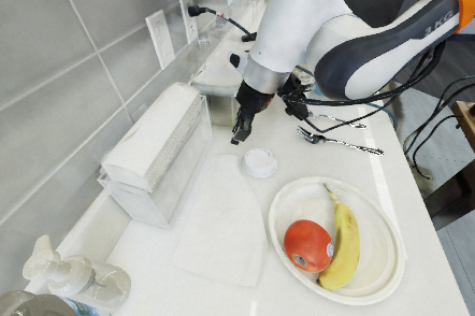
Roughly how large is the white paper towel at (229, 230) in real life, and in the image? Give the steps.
True size ≈ 20.2 cm
Edges: (211, 278), (248, 184)
Apparent size = √((248 − 211)² + (278 − 184)²) = 101 px
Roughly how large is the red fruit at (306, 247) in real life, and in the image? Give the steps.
True size ≈ 7.5 cm
Edges: (292, 262), (324, 230)
Apparent size = √((324 − 292)² + (262 − 230)²) = 45 px
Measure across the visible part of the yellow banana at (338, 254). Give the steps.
True size ≈ 14.7 cm
Edges: (336, 288), (342, 204)
Apparent size = √((342 − 336)² + (288 − 204)²) = 84 px
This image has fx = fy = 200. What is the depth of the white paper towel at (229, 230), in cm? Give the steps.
Distance = focal length × true size ÷ apparent size = 200 × 20.2 ÷ 101 = 40.0 cm
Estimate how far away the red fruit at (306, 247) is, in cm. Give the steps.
Distance = focal length × true size ÷ apparent size = 200 × 7.5 ÷ 45 = 33.3 cm
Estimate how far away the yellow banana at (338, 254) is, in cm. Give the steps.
Distance = focal length × true size ÷ apparent size = 200 × 14.7 ÷ 84 = 35.0 cm
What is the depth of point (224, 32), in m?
0.896
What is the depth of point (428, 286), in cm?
31.7
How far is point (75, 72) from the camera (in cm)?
29.6
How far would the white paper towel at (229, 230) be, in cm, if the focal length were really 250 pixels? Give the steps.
Distance = focal length × true size ÷ apparent size = 250 × 20.2 ÷ 101 = 50.0 cm
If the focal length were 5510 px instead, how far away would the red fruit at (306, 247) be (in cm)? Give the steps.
Distance = focal length × true size ÷ apparent size = 5510 × 7.5 ÷ 45 = 918.3 cm
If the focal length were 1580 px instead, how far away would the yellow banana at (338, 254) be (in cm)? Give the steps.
Distance = focal length × true size ÷ apparent size = 1580 × 14.7 ÷ 84 = 276.5 cm
